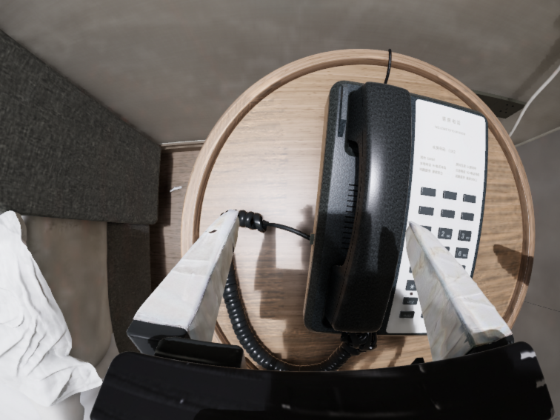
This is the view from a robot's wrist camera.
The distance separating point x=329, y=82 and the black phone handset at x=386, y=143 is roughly 131 mm.
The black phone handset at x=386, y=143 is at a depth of 172 mm.
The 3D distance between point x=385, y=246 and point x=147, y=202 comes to 641 mm.
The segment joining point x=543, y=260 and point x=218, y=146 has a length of 927 mm.
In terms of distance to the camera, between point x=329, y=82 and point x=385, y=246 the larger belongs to point x=329, y=82.
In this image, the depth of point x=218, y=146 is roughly 263 mm.
